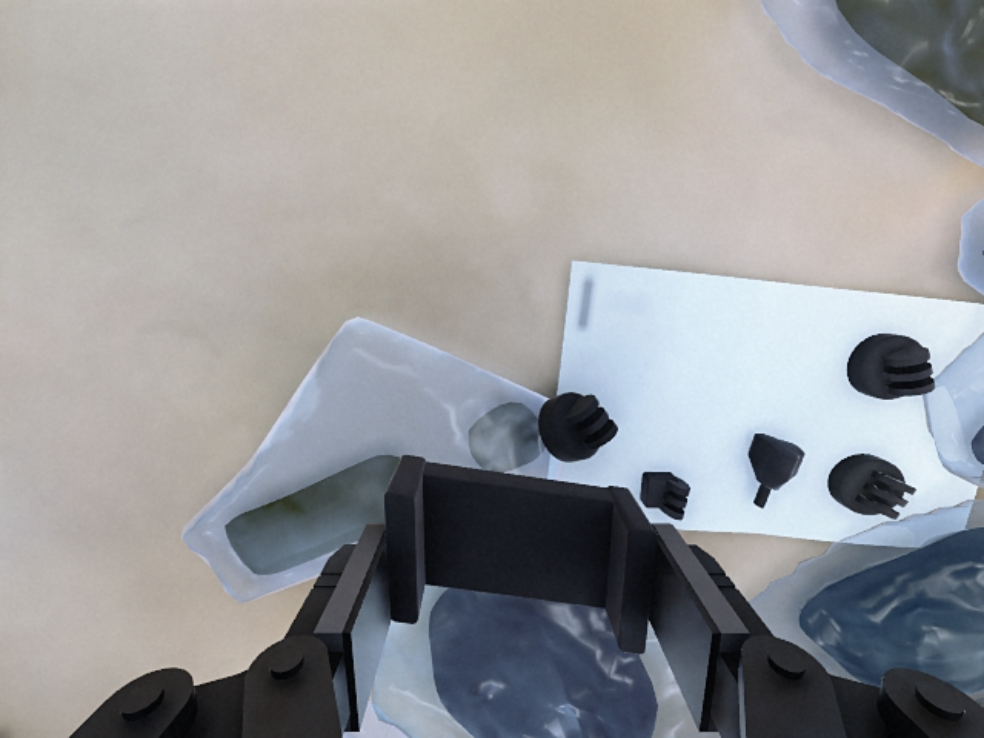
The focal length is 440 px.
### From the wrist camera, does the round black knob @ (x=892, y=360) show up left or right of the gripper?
right

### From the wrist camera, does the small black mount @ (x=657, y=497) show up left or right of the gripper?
right

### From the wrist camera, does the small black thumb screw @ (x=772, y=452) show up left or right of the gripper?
right

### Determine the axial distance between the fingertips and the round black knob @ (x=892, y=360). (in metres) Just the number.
0.065

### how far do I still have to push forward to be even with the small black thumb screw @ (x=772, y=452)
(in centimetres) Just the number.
6.3

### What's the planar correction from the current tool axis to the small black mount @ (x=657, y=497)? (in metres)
0.063 to the right, 0.021 down

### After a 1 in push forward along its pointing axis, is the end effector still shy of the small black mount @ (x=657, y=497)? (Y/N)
Y

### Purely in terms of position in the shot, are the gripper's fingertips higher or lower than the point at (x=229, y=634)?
higher

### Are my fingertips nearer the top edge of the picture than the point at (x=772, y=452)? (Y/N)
N

